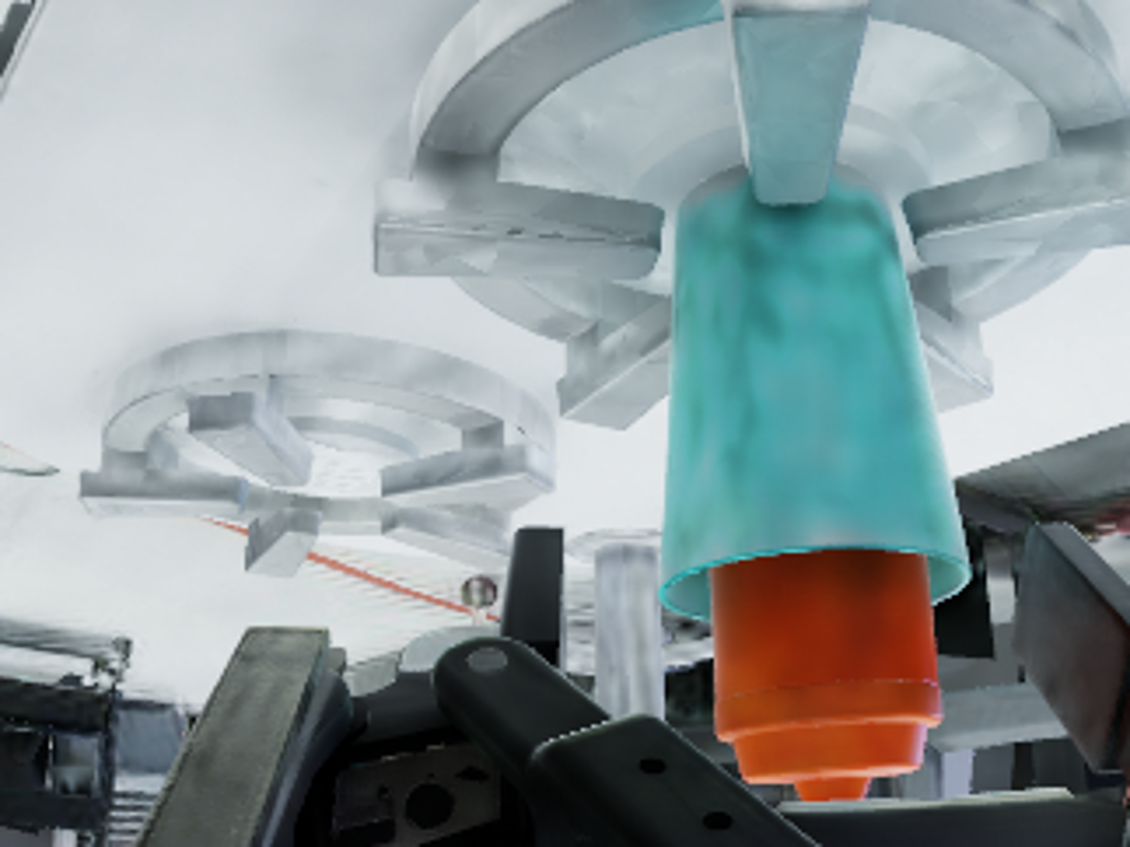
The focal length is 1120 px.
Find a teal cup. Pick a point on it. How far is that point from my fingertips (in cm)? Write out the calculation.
Where the fingertips would meet: at (787, 562), depth ≈ 17.2 cm
Teal cup: at (834, 320), depth ≈ 16.3 cm
Forward = object depth − fingertip depth = 16.3 − 17.2 = -0.9 cm
Right of the fingertips ≈ 0.6 cm
Down from the fingertips ≈ -3.6 cm
Distance = √(forward² + right² + down²) = √((-0.9)² + 0.6² + (-3.6)²) = 3.8 cm
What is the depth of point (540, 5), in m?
0.146
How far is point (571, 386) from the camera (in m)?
0.239
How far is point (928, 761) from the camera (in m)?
1.127
